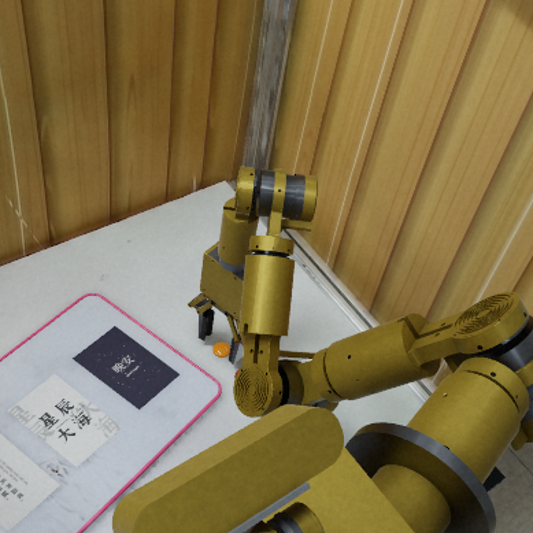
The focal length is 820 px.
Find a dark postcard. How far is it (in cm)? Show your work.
Pixel: (134, 385)
Opposite edges: (93, 342), (160, 392)
Size in pixels = √((160 − 93)² + (392 − 342)²) = 84 px
True size ≈ 14.3 cm
Distance = focal length × true size ÷ size in pixels = 820 × 14.3 ÷ 84 = 139.6 cm
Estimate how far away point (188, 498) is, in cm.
50.2
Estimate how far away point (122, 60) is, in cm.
126.6
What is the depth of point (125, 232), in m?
1.514
